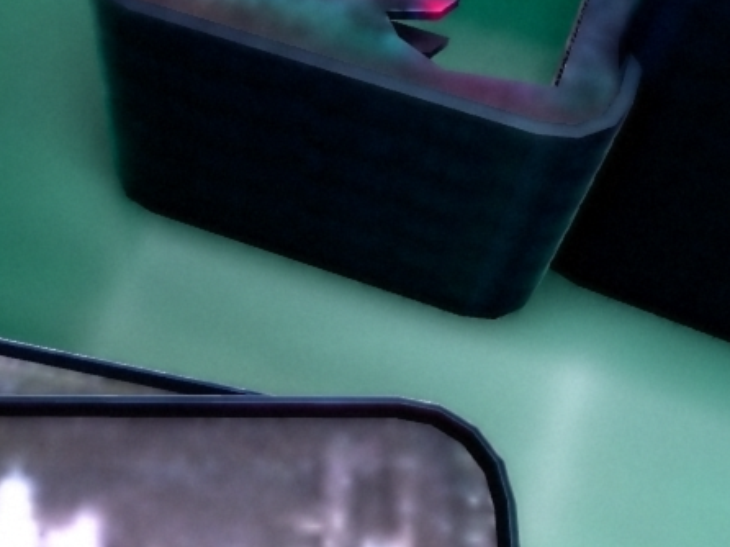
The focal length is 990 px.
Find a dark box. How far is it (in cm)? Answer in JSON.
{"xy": [347, 143], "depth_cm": 14.5}
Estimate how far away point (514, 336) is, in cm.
17.1
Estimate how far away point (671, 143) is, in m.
0.141
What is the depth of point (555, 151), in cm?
13.3
